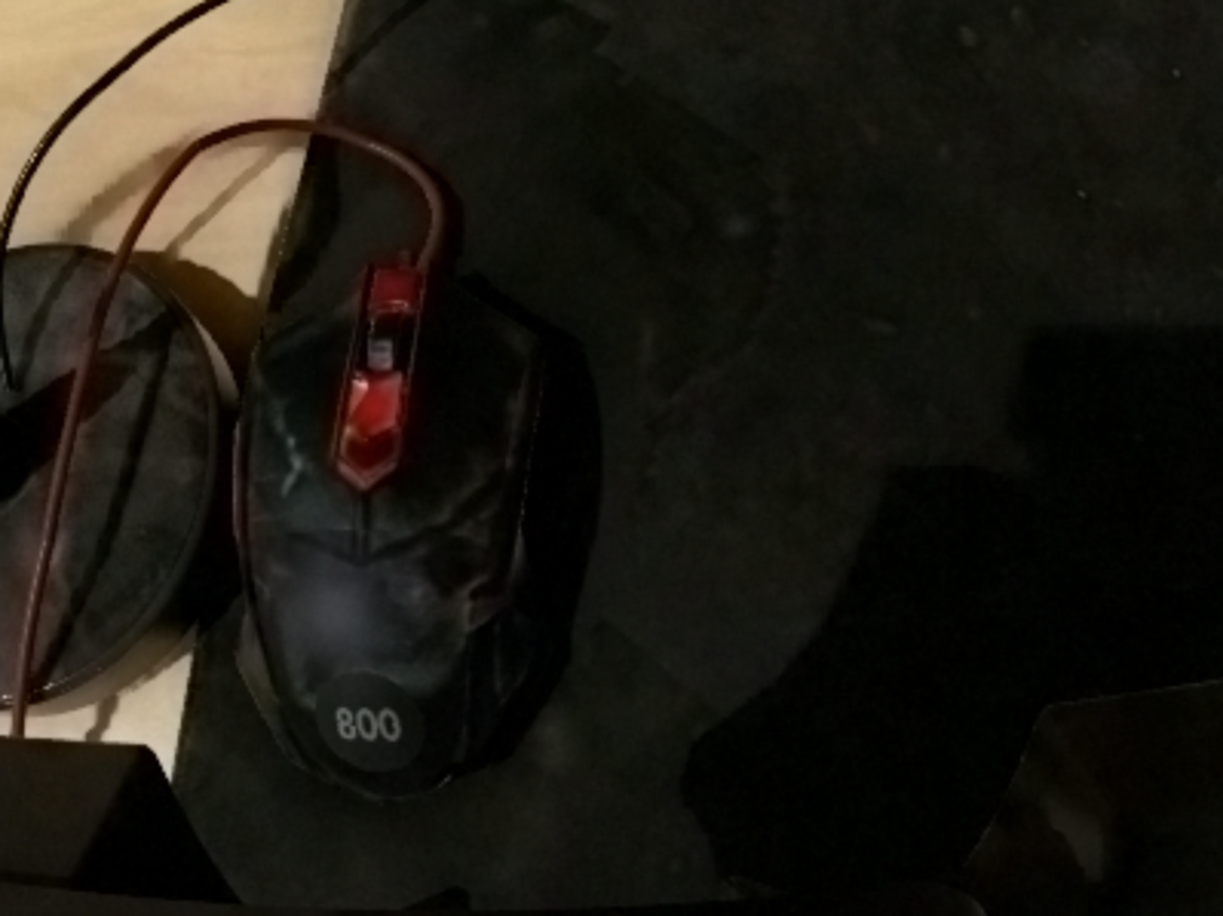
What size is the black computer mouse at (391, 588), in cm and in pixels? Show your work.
True size ≈ 11.8 cm
Endpoints: (385, 269), (396, 802)
Apparent size = √((396 - 385)² + (802 - 269)²) = 533 px
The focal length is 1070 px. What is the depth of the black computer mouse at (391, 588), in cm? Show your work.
Distance = focal length · true size / apparent size = 1070 · 11.8 / 533 = 23.7 cm
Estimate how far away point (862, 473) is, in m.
0.243
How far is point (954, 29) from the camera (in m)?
0.280
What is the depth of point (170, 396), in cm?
23.5
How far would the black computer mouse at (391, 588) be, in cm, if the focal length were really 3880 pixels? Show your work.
Distance = focal length · true size / apparent size = 3880 · 11.8 / 533 = 85.9 cm
